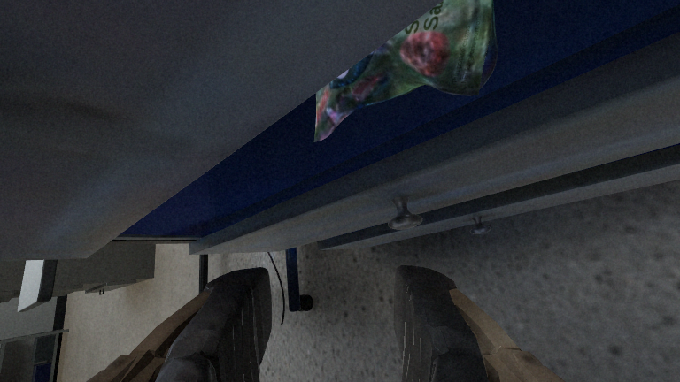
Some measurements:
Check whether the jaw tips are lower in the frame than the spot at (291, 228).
Yes.
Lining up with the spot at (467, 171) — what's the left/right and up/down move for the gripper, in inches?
3.6in right and 1.2in up to line up with the spot at (467, 171).
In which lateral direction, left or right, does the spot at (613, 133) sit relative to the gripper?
Should be right.
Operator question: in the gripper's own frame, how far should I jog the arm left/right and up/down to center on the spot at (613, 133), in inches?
To center the spot at (613, 133) on the tool axis, the gripper moves 6.6in right and 2.2in up.
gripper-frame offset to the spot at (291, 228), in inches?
The fingertips will meet the spot at (291, 228) after a gripper-frame move of 2.0in left, 1.9in down and 8.1in forward.
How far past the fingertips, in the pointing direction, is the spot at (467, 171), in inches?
Roughly 4.3in ahead of the tips.
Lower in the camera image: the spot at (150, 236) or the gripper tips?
The gripper tips are lower in the camera image.
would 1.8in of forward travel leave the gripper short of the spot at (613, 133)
yes
